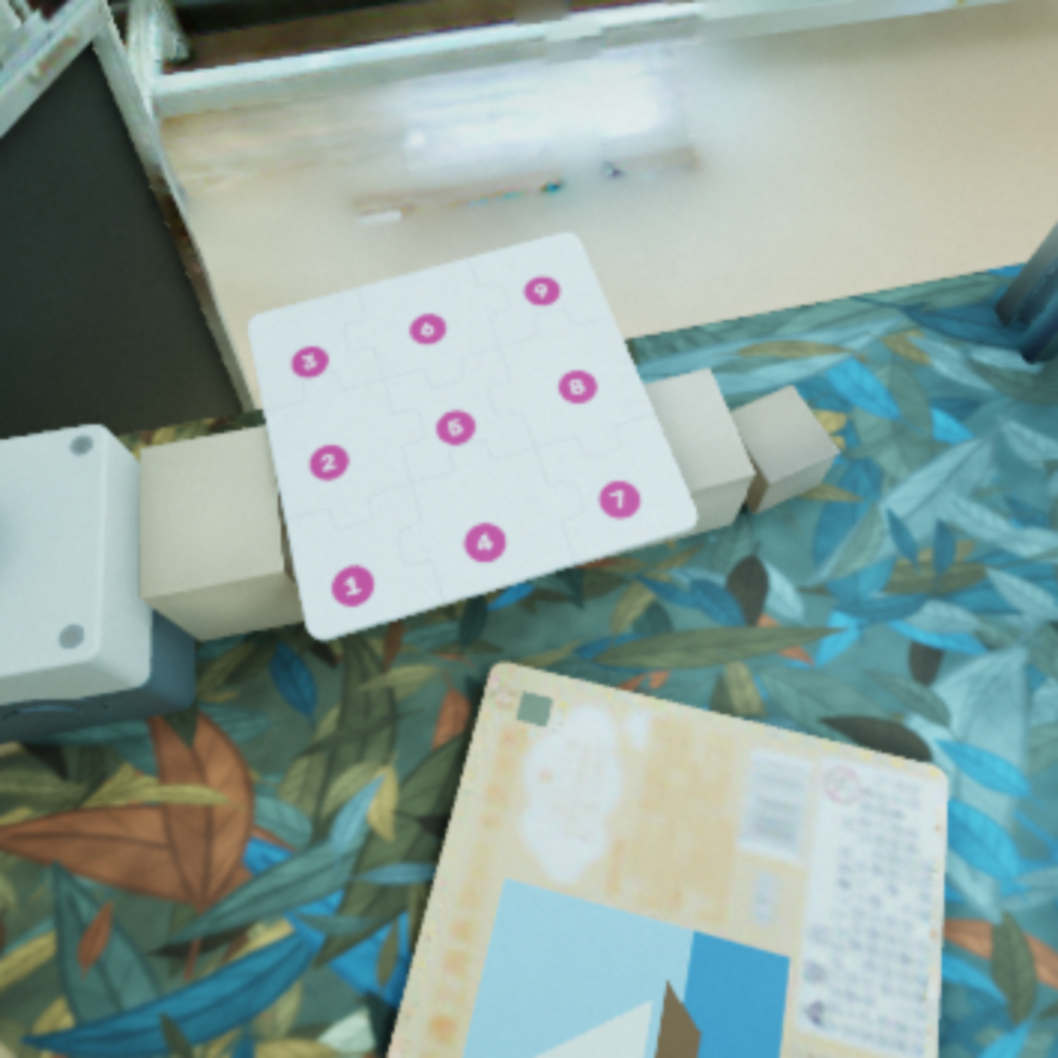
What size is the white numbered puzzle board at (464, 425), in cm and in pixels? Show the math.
True span ~ 11.9 cm
Edges: (278, 481), (638, 373)
Apparent span = sqrt((638 - 278)**2 + (481 - 373)**2) = 376 px
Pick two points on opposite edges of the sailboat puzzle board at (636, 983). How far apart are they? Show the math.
True span ~ 14.6 cm
Edges: (421, 932), (937, 1056)
Apparent span = sqrt((937 - 421)**2 + (1056 - 932)**2) = 531 px
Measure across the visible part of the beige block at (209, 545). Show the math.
True span ~ 6.8 cm
Edges: (189, 439), (227, 636)
Apparent span = sqrt((227 - 189)**2 + (636 - 439)**2) = 201 px
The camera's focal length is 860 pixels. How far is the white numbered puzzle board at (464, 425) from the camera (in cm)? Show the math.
Distance from the camera = focal length * true span / apparent span = 860 * 11.9 / 376 = 27.2 cm
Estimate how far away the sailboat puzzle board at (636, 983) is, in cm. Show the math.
Distance from the camera = focal length * true span / apparent span = 860 * 14.6 / 531 = 23.6 cm
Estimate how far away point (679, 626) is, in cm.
29.6
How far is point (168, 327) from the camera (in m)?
0.904
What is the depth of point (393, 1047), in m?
0.242
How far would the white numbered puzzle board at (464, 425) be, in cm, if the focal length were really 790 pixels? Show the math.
Distance from the camera = focal length * true span / apparent span = 790 * 11.9 / 376 = 25.0 cm
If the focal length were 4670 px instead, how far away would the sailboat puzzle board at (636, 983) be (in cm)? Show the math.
Distance from the camera = focal length * true span / apparent span = 4670 * 14.6 / 531 = 128.4 cm
